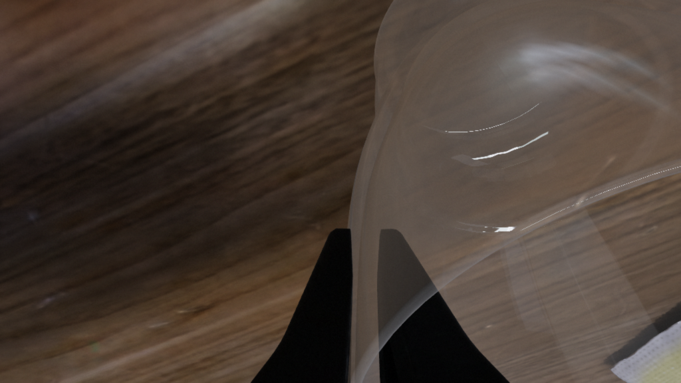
[request] Q: distance between the spot at pixel (171, 342) and the spot at pixel (118, 366) in millimetres?
[reply] 29
[request] How far is the spot at pixel (247, 205) from me, looking through this camera in millimetres?
[reply] 196
[request] Which is farther from the spot the photo was taken from, the spot at pixel (15, 264) or the spot at pixel (171, 50)?
[reply] spot at pixel (15, 264)
[request] distance from camera to the spot at pixel (118, 366) in millimetres?
[reply] 252
